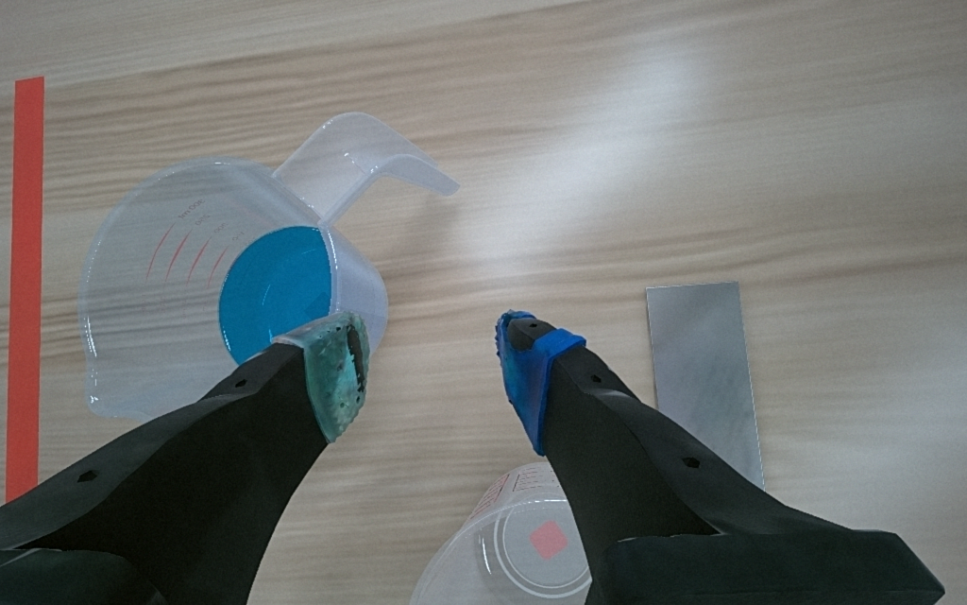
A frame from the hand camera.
The fingertips would draw even with the surface at (63, 92) after a forward move of 20.0 cm.
Looking through the camera, the surface at (29, 425) is about 24.6 cm away.
To reach the surface at (63, 92), the hand has to go left.
For the fingers to line up with the surface at (29, 425), the hand should shift 23.9 cm to the left.
Measured at the fingertips, my distance to the surface at (484, 112) is 15.5 cm.
